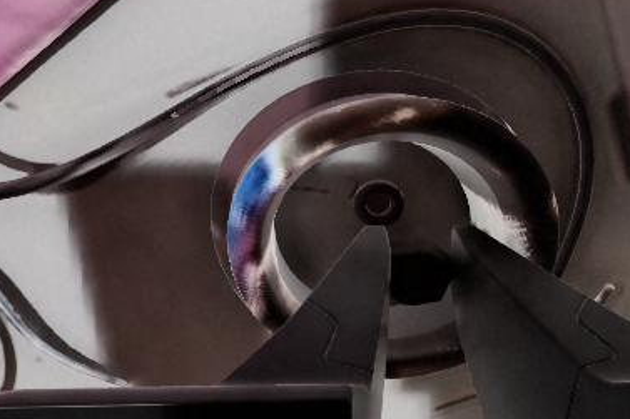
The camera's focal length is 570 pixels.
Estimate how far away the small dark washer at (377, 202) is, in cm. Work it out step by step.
Physical size ≈ 1.2 cm
Edges: (353, 202), (403, 202)
Apparent size = 403 - 353 = 50 px
Distance from the camera = focal length × physical size / apparent size = 570 × 1.2 / 50 = 13.7 cm
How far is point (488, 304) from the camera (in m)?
0.09
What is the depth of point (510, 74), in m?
0.12
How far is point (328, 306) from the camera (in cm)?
7.6
